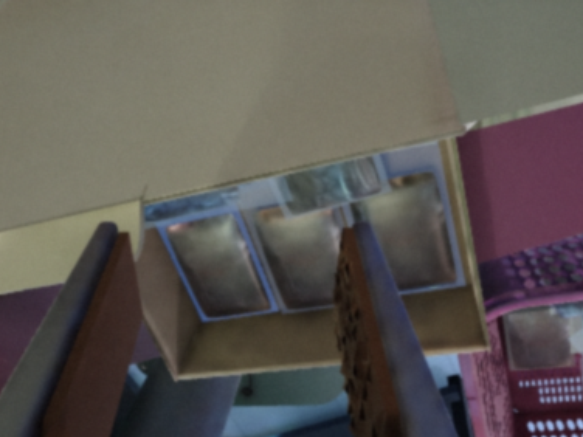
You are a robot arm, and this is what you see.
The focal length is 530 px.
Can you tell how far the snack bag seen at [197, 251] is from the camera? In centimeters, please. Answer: ~53.8 centimeters
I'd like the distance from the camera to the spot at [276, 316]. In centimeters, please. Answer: ~57.8 centimeters
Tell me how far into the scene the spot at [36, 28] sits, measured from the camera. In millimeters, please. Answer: ~325 millimeters
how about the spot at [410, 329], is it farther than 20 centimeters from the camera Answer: nope
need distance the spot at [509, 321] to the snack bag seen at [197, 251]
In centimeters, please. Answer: ~59.8 centimeters
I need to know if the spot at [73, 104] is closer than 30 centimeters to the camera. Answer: yep
